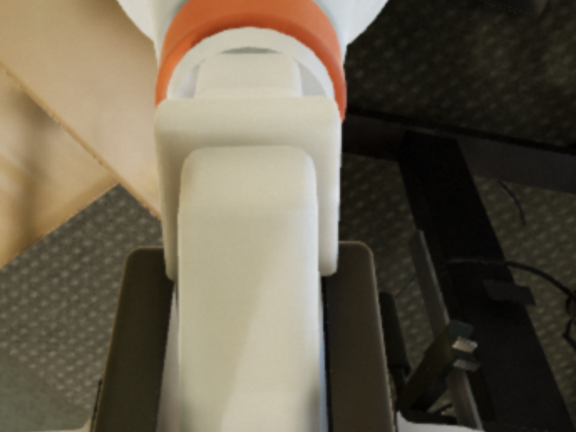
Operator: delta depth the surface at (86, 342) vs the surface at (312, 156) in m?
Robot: 1.47 m
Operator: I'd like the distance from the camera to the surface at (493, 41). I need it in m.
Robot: 1.22 m
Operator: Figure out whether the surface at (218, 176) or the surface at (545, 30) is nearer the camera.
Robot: the surface at (218, 176)
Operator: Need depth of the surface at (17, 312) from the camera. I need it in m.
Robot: 1.51 m
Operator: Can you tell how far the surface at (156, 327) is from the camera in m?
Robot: 0.09 m
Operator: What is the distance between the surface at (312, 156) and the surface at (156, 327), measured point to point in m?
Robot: 0.03 m
